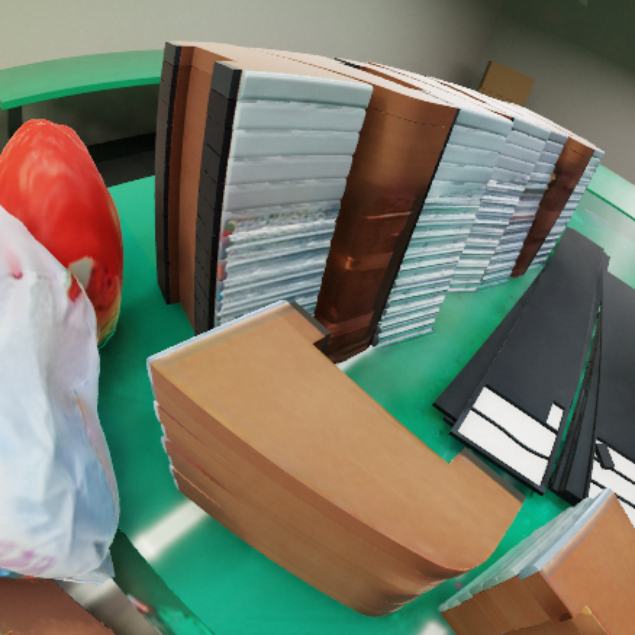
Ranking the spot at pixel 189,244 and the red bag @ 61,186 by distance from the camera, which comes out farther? spot at pixel 189,244
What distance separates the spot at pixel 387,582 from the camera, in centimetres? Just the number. 15.1
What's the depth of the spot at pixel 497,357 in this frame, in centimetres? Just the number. 37.7
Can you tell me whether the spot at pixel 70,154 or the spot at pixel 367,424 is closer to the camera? spot at pixel 367,424
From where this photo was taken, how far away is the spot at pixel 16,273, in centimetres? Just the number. 16.4
